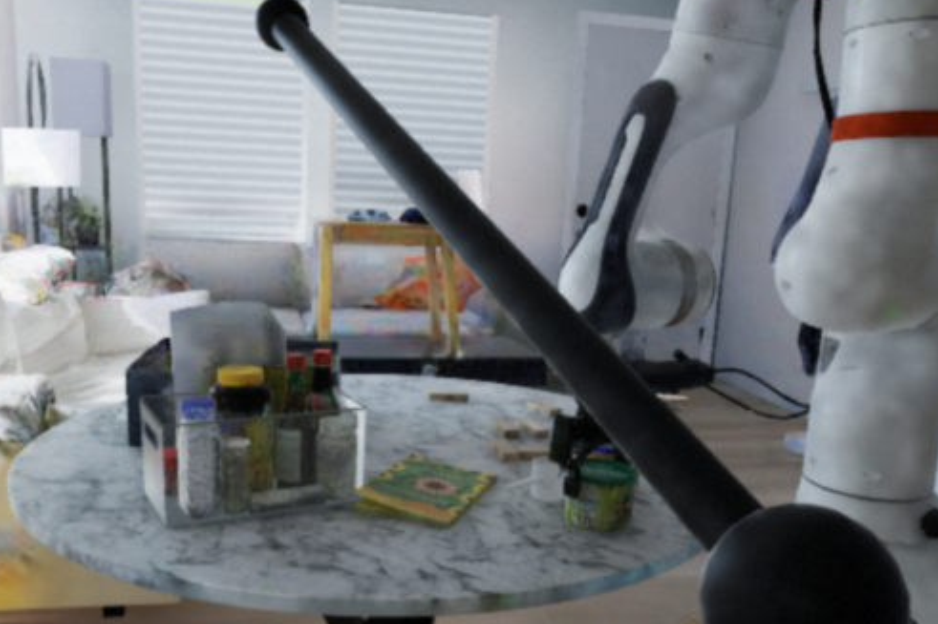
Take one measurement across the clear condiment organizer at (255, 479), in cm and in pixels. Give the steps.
Real size ~ 26.7 cm
Edges: (143, 462), (364, 449)
Size in pixels = sqrt((364 - 143)**2 + (462 - 449)**2) = 221 px
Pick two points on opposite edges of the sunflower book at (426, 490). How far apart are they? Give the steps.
Real size ~ 14.2 cm
Edges: (368, 480), (477, 500)
Size in pixels = sqrt((477 - 368)**2 + (500 - 480)**2) = 111 px
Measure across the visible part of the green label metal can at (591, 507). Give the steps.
Real size ~ 8.3 cm
Edges: (565, 507), (633, 507)
Size in pixels = 633 - 565 = 68 px
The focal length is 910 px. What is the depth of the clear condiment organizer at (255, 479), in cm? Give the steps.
Depth = focal length * real size / size in pixels = 910 * 26.7 / 221 = 109.9 cm
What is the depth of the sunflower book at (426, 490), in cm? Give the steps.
Depth = focal length * real size / size in pixels = 910 * 14.2 / 111 = 116.4 cm
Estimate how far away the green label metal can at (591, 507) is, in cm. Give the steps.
Depth = focal length * real size / size in pixels = 910 * 8.3 / 68 = 111.1 cm
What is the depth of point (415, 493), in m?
1.16
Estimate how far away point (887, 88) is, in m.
0.72
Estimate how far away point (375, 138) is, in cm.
47.6
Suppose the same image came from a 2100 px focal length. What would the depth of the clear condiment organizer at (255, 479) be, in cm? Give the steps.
Depth = focal length * real size / size in pixels = 2100 * 26.7 / 221 = 253.7 cm
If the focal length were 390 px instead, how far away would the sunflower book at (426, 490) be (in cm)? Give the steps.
Depth = focal length * real size / size in pixels = 390 * 14.2 / 111 = 49.9 cm
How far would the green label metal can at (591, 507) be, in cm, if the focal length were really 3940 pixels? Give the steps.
Depth = focal length * real size / size in pixels = 3940 * 8.3 / 68 = 480.9 cm
